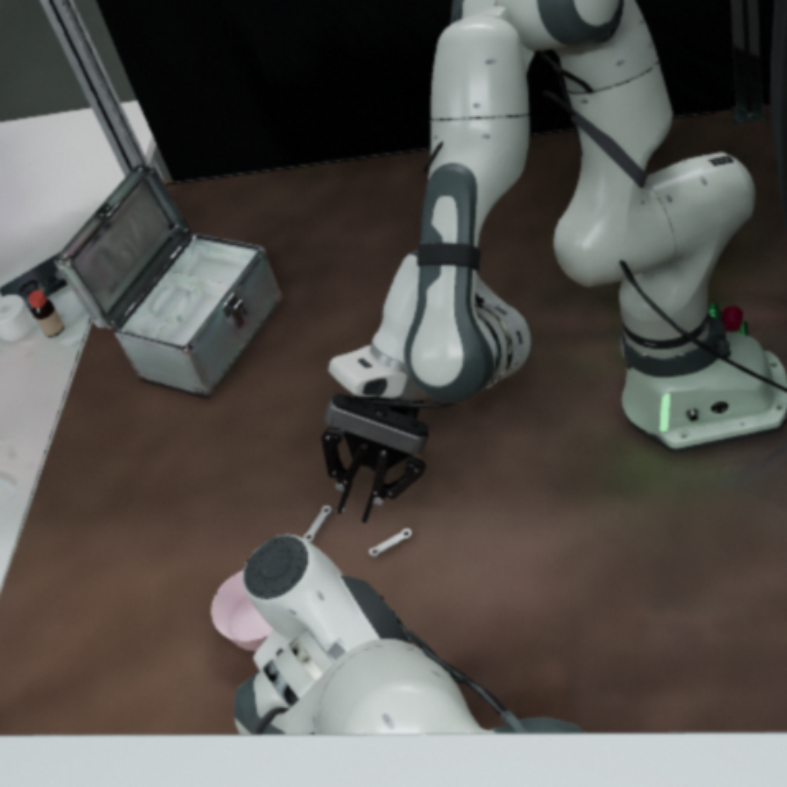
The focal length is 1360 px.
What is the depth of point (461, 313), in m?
1.474
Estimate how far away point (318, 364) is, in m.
2.204
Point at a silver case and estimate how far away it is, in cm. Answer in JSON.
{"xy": [135, 247], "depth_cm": 228.8}
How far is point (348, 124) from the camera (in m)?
2.495
